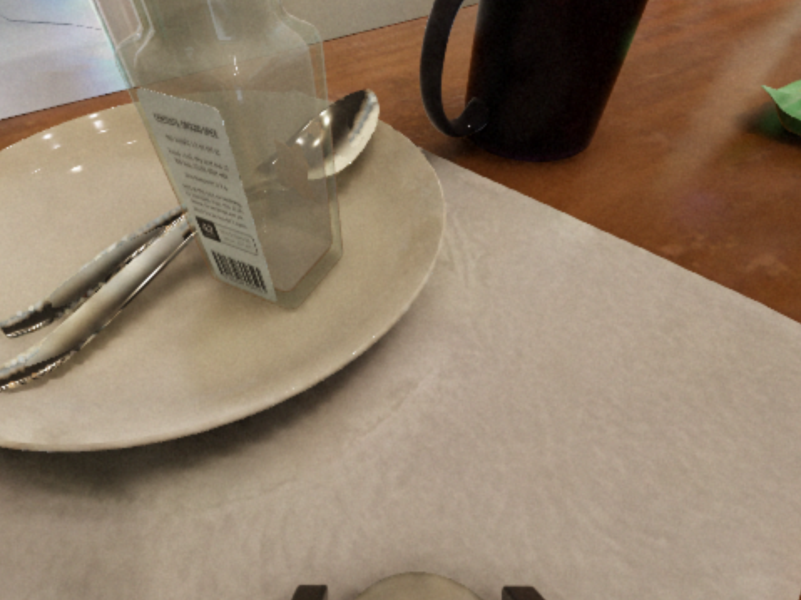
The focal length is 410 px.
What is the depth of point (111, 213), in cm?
20.7
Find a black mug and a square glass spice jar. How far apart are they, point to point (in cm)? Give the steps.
Black mug: pixel (525, 82), depth ≈ 21.0 cm
Square glass spice jar: pixel (193, 64), depth ≈ 10.1 cm
Difference across the image ≈ 13.8 cm
Depth difference = 21.0 - 10.1 = 10.9 cm
Total distance = sqrt(difference across the image^2 + depth difference^2) = sqrt(13.8^2 + 10.9^2) = 17.6 cm
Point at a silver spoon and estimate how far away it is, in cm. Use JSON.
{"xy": [34, 356], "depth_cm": 14.3}
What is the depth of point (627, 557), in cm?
11.7
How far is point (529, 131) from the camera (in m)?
0.226
